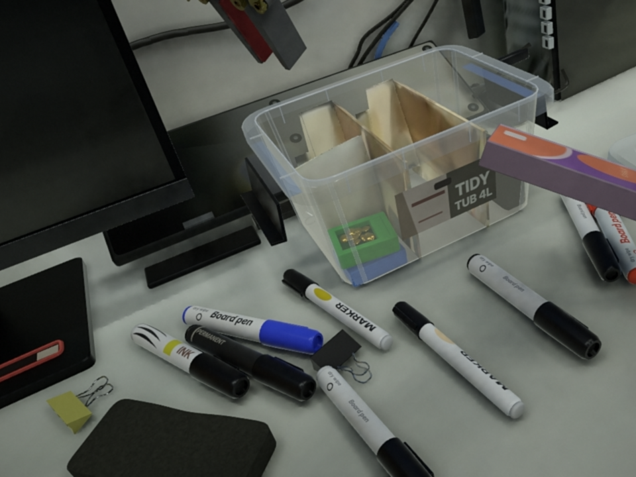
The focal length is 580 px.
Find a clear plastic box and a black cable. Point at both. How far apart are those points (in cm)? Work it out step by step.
Clear plastic box: pixel (381, 212), depth ≈ 46.4 cm
Black cable: pixel (179, 32), depth ≈ 59.0 cm
Offset across the image ≈ 28.3 cm
Depth offset = 59.0 - 46.4 = 12.6 cm
Total distance = sqrt(offset across the image^2 + depth offset^2) = sqrt(28.3^2 + 12.6^2) = 31.0 cm
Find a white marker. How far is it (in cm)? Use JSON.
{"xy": [249, 326], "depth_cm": 46.0}
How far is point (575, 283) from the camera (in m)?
0.465
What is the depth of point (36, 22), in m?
0.399
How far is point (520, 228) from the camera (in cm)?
53.3
